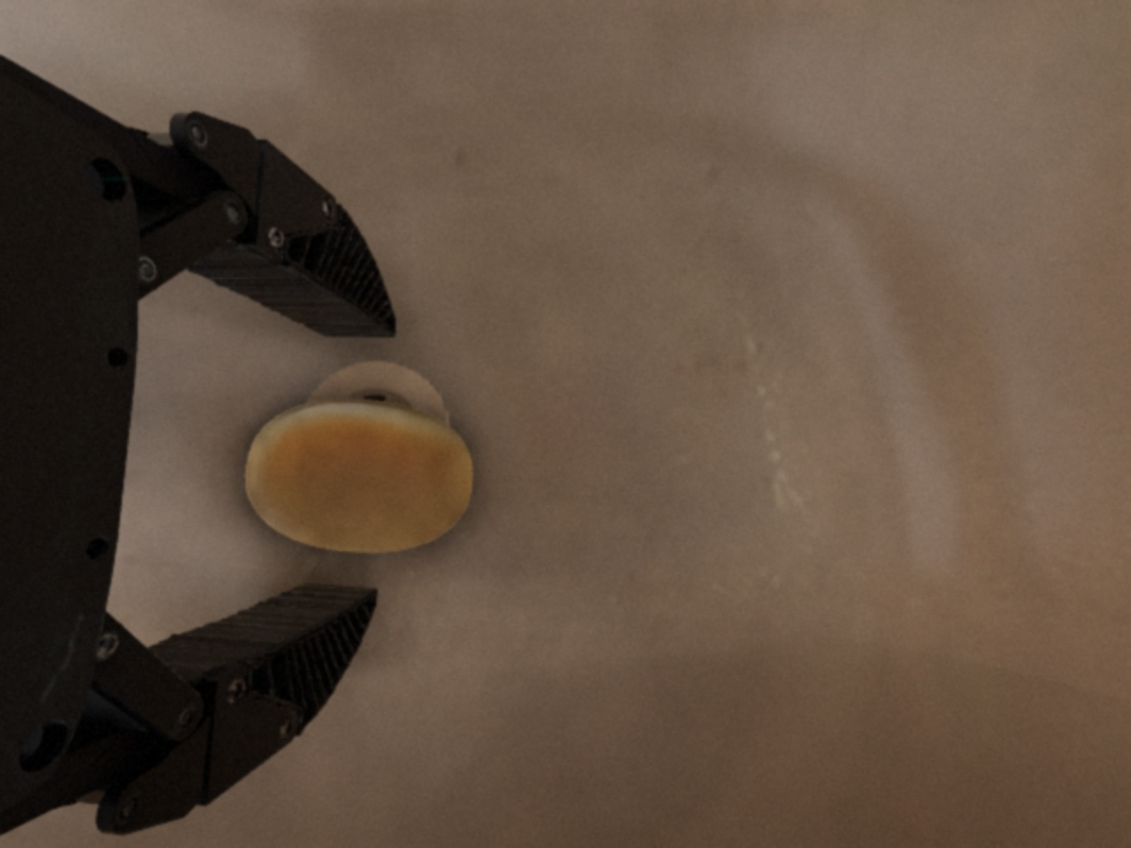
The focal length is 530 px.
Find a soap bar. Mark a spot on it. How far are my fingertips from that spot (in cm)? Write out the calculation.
Where the fingertips would meet: pixel (366, 459), depth ≈ 19.1 cm
Soap bar: pixel (352, 499), depth ≈ 18.4 cm
Ahead = object depth - fingertip depth = 18.4 - 19.1 = -0.7 cm
Right of the fingertips ≈ -0.2 cm
Down from the fingertips ≈ 1.3 cm
Distance = √(ahead² + right² + down²) = √((-0.7)² + (-0.2)² + 1.3²) = 1.5 cm
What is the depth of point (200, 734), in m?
0.10
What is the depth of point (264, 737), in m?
0.12
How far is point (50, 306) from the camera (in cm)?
6.1
